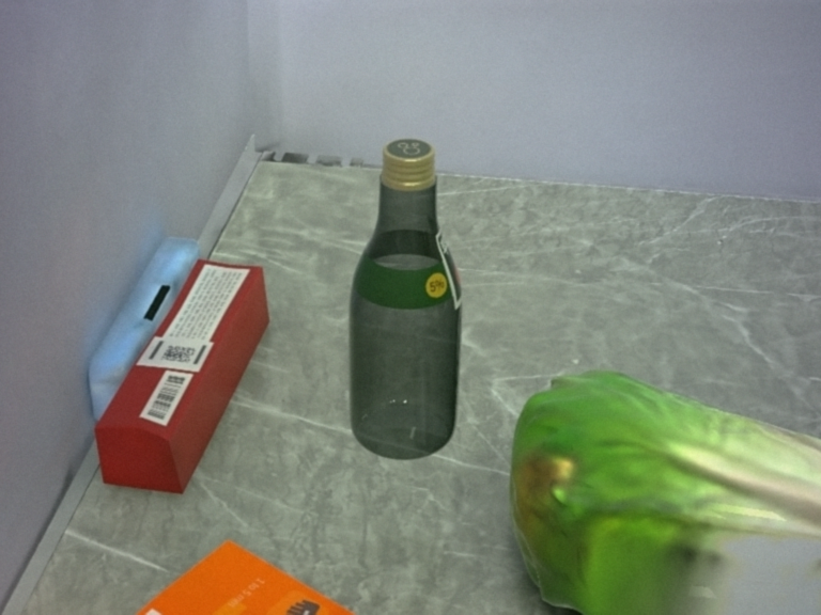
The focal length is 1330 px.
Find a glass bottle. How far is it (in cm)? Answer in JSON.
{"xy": [409, 390], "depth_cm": 75.3}
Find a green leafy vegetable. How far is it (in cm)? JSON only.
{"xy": [647, 484], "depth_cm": 62.1}
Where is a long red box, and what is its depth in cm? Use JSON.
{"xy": [130, 438], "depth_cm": 74.5}
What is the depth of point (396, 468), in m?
0.781
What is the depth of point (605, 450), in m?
0.638
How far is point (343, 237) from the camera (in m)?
1.016
